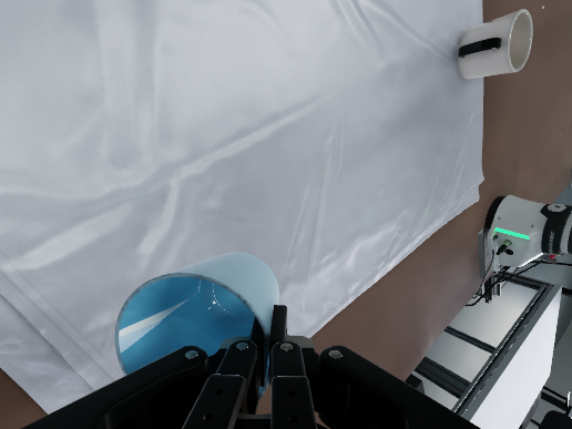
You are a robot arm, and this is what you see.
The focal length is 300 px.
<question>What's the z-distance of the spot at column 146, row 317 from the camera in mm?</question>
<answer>156 millimetres.</answer>
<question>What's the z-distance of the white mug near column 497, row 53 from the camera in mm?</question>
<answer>547 millimetres.</answer>
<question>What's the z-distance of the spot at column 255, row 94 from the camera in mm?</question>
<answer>373 millimetres.</answer>
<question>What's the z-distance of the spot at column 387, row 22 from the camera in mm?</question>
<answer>479 millimetres.</answer>
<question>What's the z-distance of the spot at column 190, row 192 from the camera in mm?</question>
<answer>342 millimetres.</answer>
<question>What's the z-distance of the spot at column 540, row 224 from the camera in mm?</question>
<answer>735 millimetres.</answer>
